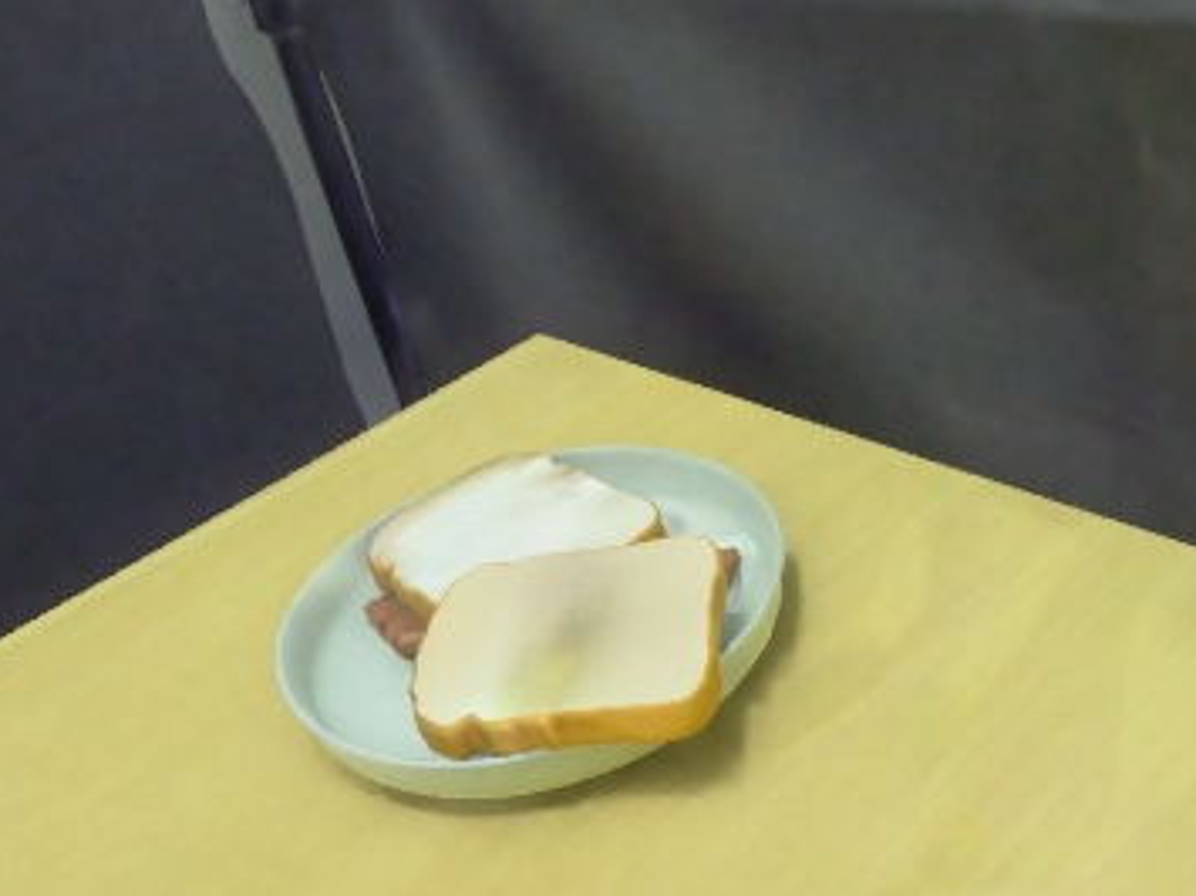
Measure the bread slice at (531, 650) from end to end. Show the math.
Physical span ~ 11.2 cm
Endpoints: (415, 661), (720, 634)
Span in pixels = sqrt((720 - 415)**2 + (661 - 634)**2) = 306 px
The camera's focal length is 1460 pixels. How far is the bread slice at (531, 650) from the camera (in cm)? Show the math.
Distance from the camera = focal length * physical span / span in pixels = 1460 * 11.2 / 306 = 53.4 cm
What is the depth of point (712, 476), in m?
0.643
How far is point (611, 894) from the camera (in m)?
0.488
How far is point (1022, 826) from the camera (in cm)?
48.1
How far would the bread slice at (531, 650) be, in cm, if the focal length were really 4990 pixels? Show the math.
Distance from the camera = focal length * physical span / span in pixels = 4990 * 11.2 / 306 = 182.6 cm
